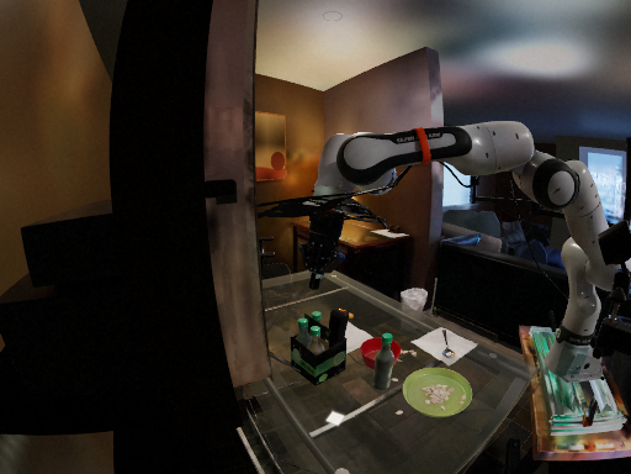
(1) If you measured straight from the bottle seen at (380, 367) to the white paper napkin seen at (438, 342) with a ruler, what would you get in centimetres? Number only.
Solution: 31
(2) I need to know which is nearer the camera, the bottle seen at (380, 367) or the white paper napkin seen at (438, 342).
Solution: bottle
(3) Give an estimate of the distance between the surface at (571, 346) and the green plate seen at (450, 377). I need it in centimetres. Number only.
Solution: 38
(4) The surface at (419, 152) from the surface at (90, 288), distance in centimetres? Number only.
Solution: 53
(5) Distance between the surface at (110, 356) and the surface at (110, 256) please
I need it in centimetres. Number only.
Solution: 13
